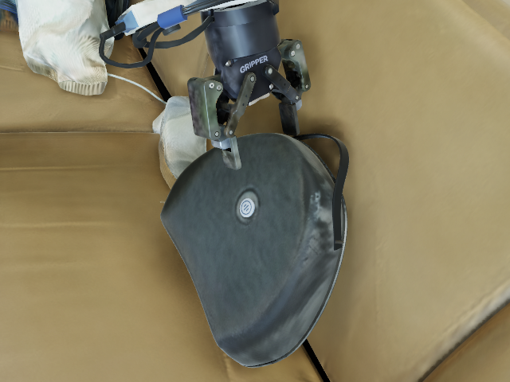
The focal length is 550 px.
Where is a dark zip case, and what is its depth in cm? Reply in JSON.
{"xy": [247, 220], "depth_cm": 60.6}
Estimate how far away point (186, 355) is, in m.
0.651
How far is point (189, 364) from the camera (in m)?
0.645
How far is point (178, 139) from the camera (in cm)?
87.5
